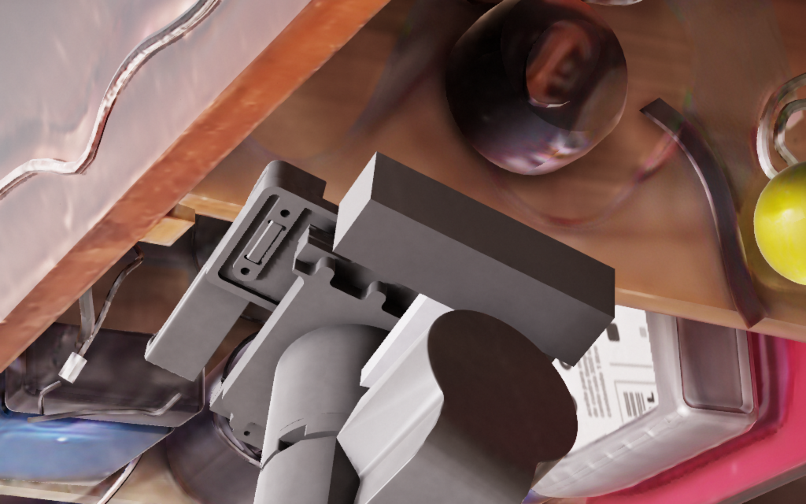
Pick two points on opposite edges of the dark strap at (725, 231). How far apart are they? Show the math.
Actual size ≈ 12.0 cm
Edges: (660, 97), (766, 315)
Size in the image = √((766 − 660)² + (315 − 97)²) = 242 px
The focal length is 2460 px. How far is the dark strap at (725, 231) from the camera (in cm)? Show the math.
Distance from the camera = focal length × actual size / size in the image = 2460 × 12.0 / 242 = 122.0 cm
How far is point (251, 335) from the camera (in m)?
1.442
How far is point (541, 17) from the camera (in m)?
1.140
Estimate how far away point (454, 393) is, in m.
0.730
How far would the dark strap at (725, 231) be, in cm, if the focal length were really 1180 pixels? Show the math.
Distance from the camera = focal length × actual size / size in the image = 1180 × 12.0 / 242 = 58.5 cm
